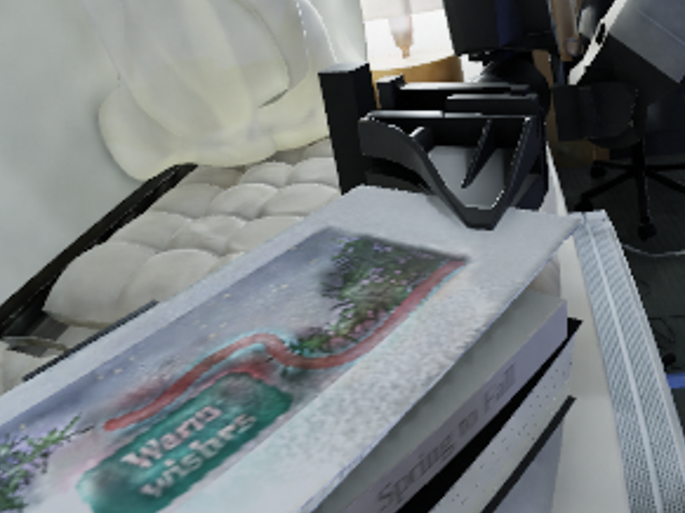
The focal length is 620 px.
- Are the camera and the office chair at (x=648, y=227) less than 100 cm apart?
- No
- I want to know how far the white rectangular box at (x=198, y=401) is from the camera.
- 18.6 cm
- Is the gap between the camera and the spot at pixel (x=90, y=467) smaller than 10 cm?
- No
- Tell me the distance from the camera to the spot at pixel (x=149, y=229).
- 56.3 cm
